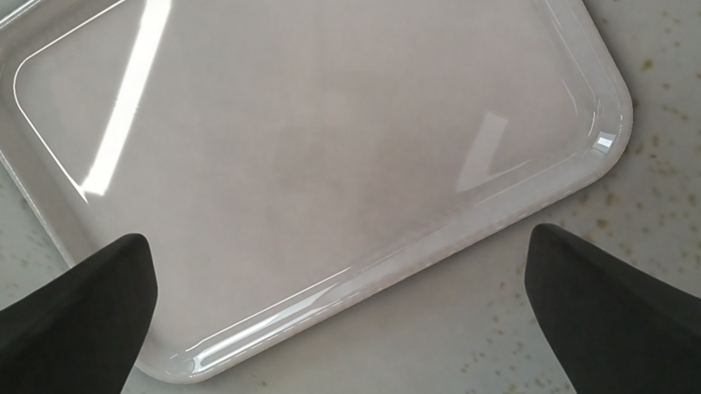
**Question:** What depth would a depth sensor at the camera report for the white tray @ 251,20? I need it in millimeters.
**Answer:** 216 millimeters.

**Question:** Is the white tray @ 251,20 on the left or right of the gripper as seen in the photo?
**Answer:** Left.

**Question:** Give me the depth of the point at 426,77. I need it in millimeters.
**Answer:** 213 millimeters.

**Question:** Gripper pointing at the point at 426,77 with under 22 millimeters of offset from its axis? Reply YES or NO.
**Answer:** NO.

**Question:** In the tool frame, what's the up-or-down component of the offset to the white tray @ 251,20 from the tool axis? I need it in millimeters.
**Answer:** Up by 48 millimeters.

